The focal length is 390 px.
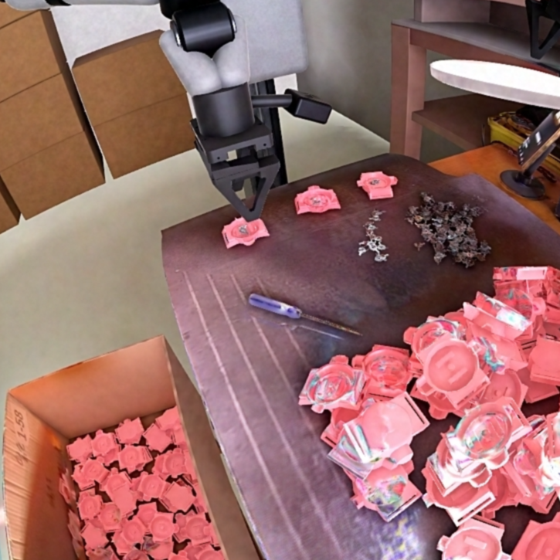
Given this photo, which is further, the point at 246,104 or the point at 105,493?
the point at 105,493

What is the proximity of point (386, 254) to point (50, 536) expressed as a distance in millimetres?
689

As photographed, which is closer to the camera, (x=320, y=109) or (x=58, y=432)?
(x=320, y=109)

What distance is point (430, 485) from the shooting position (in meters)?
0.251

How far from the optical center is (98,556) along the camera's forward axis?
0.511 m

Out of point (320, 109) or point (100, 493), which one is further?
point (100, 493)

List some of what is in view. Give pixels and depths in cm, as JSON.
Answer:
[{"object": "white round disc", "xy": [488, 72], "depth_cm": 22.1}, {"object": "round phone stand", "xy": [528, 183], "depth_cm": 52.0}]

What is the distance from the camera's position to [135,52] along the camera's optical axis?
167.0cm

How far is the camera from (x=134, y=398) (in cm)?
70.0

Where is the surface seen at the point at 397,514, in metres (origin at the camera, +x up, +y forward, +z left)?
(-0.171, 0.241, -0.086)

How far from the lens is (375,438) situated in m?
0.263

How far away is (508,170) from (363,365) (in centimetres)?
46.4

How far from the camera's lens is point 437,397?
28.4 centimetres

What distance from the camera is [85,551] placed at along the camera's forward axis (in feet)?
1.777

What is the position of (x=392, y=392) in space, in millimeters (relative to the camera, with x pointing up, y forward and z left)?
(-92, 305, -93)

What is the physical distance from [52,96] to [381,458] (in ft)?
6.970

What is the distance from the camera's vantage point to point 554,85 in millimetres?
202
